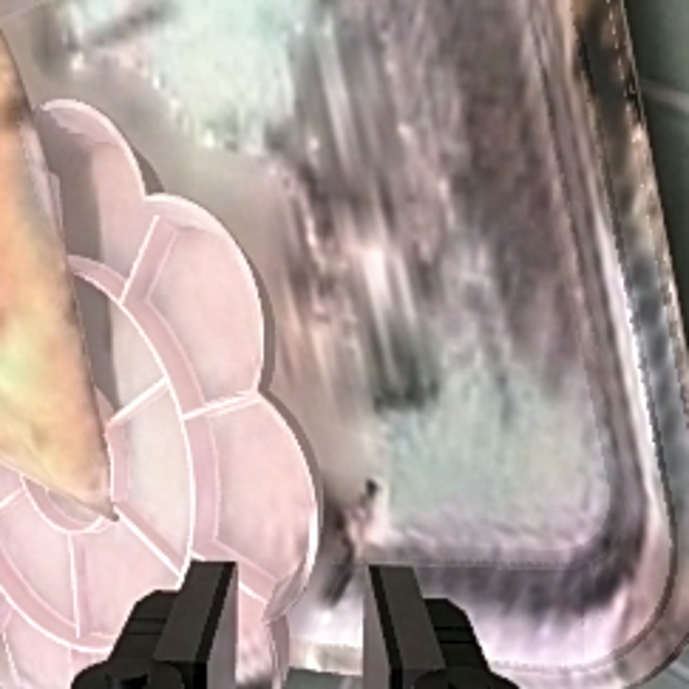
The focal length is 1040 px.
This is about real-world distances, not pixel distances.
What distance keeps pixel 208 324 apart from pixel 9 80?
7.0 centimetres

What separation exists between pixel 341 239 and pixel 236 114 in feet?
0.118

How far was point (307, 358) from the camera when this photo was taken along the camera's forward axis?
0.225 m

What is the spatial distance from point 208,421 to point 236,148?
0.198 ft

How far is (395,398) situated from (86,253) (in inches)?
3.48

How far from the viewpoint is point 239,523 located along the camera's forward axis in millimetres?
230

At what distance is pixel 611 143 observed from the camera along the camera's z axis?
15.9cm

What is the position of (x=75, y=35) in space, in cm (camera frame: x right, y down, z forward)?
(-6.3, -7.2, 24.3)

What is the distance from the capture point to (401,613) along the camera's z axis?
0.445 feet

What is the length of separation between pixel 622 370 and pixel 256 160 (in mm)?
90

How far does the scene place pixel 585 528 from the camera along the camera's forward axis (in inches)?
7.69

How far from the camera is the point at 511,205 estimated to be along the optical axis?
18.8 cm

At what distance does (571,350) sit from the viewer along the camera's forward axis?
0.188m

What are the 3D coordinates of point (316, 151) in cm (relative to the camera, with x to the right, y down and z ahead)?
(-0.6, -3.9, 21.0)

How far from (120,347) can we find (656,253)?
13.5cm

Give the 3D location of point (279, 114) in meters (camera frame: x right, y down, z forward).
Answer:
(-0.014, -0.047, 0.213)

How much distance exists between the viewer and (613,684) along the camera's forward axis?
0.595ft

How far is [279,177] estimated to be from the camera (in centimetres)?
21.7
